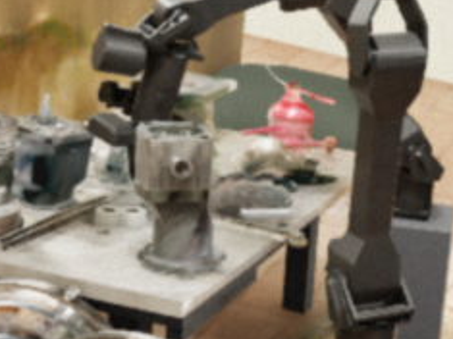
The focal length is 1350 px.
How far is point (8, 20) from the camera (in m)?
2.44
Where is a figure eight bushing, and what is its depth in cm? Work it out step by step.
Pixel: (114, 212)
Opposite edges: (94, 217), (146, 217)
Size in the image = 146 - 94 = 52 px
Real size ≈ 7.6 cm
Distance from the camera = focal length * real size / size in the image = 1350 * 7.6 / 52 = 197.3 cm
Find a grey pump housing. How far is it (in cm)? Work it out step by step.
Pixel: (162, 162)
Opposite edges: (135, 156), (213, 156)
Size in the image = 213 - 135 = 78 px
Real size ≈ 10.4 cm
Distance from the camera = focal length * real size / size in the image = 1350 * 10.4 / 78 = 180.0 cm
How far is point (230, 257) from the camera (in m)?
1.92
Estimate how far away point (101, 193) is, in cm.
214.1
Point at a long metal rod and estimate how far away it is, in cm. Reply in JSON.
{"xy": [27, 235], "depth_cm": 190.1}
